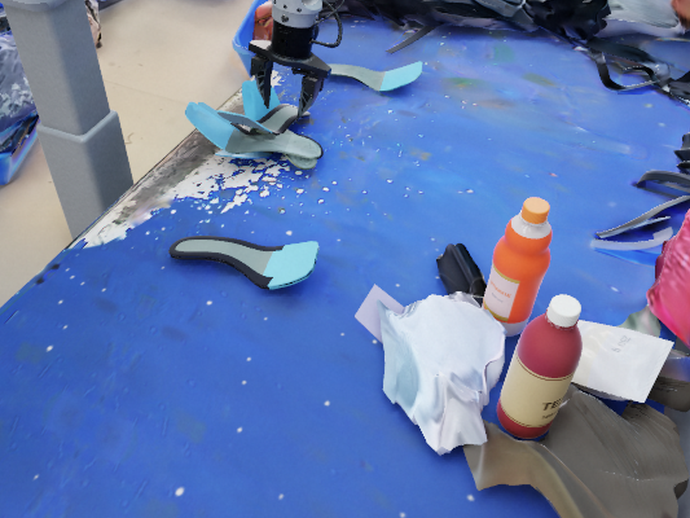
The distance from the camera to the orange bottle at (524, 240) comes out to 0.824 metres.
The picture puts the crumpled white sheet at (453, 337) at a depth of 0.904 metres.
Depth-wise, of the insole at (284, 114) and the spot at pixel (189, 386), the nearer is the spot at pixel (189, 386).
Looking through the camera, the spot at pixel (118, 323) is about 0.938 metres away.
As for the spot at pixel (238, 135) and the spot at pixel (250, 302), the farther away is the spot at pixel (238, 135).
The direct distance between the spot at pixel (109, 75) and the insole at (284, 114) works out to 1.698 metres.
The depth of the spot at pixel (109, 75) is 2.673 metres.
The segment joining the spot at pixel (469, 176) and the orange bottle at (524, 240) has a length of 0.387 metres.
